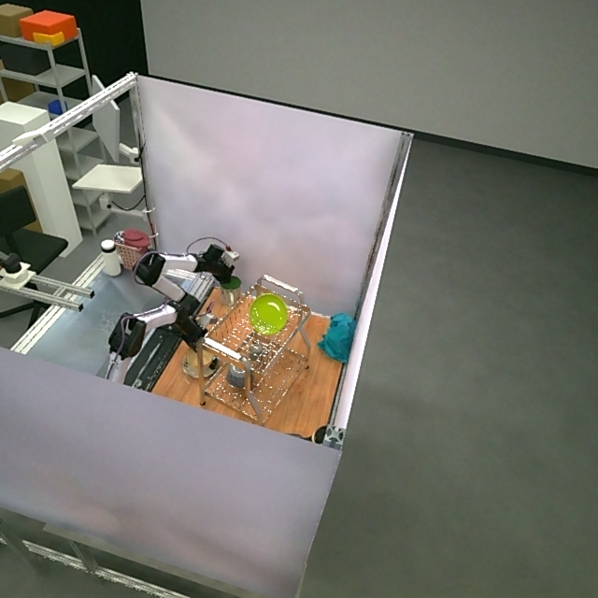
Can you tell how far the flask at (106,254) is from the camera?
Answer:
about 2.19 metres
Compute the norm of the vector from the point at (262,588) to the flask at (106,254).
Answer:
about 1.55 metres
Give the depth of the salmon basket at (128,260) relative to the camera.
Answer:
about 2.27 metres
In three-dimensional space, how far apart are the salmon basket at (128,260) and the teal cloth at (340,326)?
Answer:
about 1.08 metres
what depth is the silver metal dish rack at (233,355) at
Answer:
about 1.49 metres
